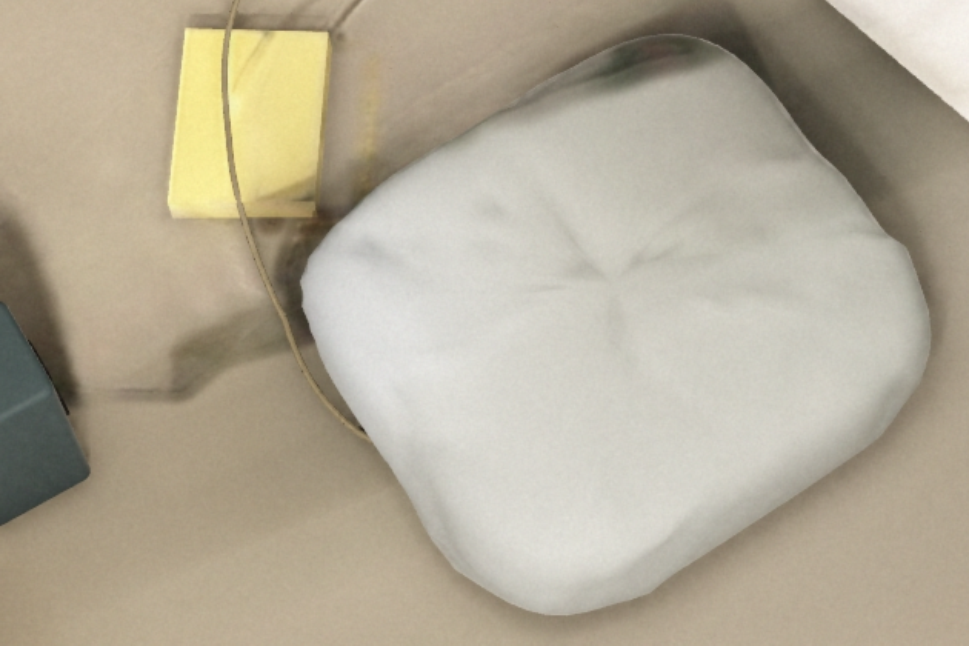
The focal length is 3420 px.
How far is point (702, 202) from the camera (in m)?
1.680
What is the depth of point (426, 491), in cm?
164.8
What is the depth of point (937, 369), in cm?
171.4
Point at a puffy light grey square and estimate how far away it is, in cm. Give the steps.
Pixel: (622, 308)
Edge pixels: (392, 470), (839, 170)
Size in the image = √((839 − 392)² + (470 − 170)²) = 538 px
Real size ≈ 26.6 cm
Distance from the camera = focal length × real size / size in the image = 3420 × 26.6 / 538 = 169.1 cm
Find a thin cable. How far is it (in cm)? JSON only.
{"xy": [228, 137], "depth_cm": 176.5}
